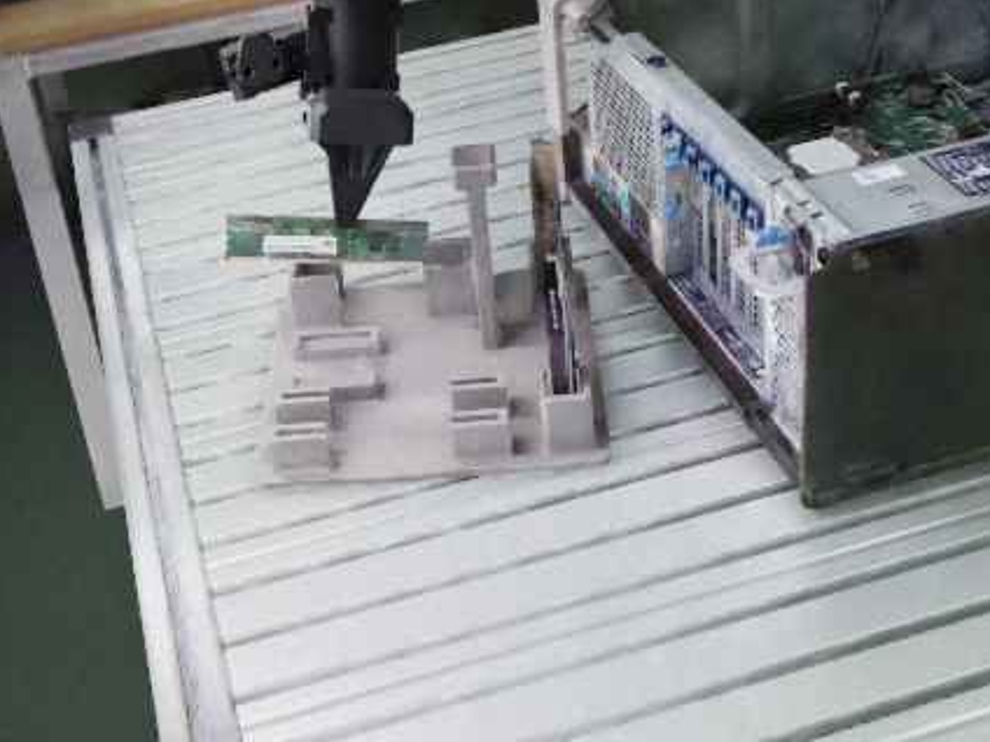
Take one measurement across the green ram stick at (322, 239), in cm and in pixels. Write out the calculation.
True span ≈ 12.9 cm
Opposite edges: (229, 236), (424, 244)
Span in the image = √((424 - 229)² + (244 - 236)²) = 195 px
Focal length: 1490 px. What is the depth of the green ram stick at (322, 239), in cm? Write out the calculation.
Distance = focal length × true span / span in the image = 1490 × 12.9 / 195 = 98.6 cm
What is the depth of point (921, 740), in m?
0.699
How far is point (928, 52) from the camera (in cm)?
121.7
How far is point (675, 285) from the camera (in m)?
1.015
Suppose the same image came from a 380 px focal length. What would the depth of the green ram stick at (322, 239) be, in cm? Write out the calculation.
Distance = focal length × true span / span in the image = 380 × 12.9 / 195 = 25.1 cm
